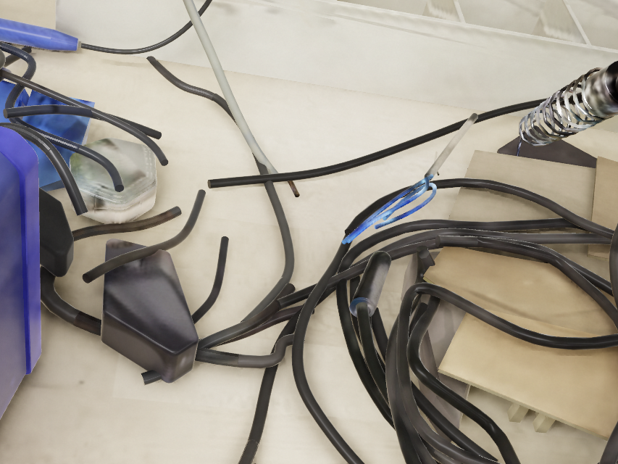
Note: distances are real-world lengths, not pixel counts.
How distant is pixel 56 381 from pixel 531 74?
427 millimetres

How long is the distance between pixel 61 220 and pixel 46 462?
0.13 metres

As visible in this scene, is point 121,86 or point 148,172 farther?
point 121,86

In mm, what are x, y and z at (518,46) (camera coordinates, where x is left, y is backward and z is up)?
(-157, -618, 139)

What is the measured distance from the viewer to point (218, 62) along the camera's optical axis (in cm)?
51.6

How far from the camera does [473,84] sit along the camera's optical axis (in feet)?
2.10

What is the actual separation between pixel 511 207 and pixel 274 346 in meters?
0.20

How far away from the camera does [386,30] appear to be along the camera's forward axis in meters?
0.60

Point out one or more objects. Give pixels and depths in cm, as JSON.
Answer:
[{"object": "soldering iron holder", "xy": [547, 147], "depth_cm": 63.4}, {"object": "power adapter", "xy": [156, 325], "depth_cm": 40.0}, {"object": "black cable", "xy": [301, 383], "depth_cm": 41.2}]

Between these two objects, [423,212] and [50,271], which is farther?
[423,212]

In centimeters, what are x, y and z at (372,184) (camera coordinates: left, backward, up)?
(-4.3, -56.0, 3.2)

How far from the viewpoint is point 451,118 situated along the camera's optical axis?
642 mm

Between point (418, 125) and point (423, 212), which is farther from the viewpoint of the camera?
point (418, 125)

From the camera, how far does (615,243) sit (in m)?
0.43

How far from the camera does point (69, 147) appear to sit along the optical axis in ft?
1.46

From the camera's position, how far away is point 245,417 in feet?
1.33

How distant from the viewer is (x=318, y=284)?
461 mm

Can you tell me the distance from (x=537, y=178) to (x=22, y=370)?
36.0cm
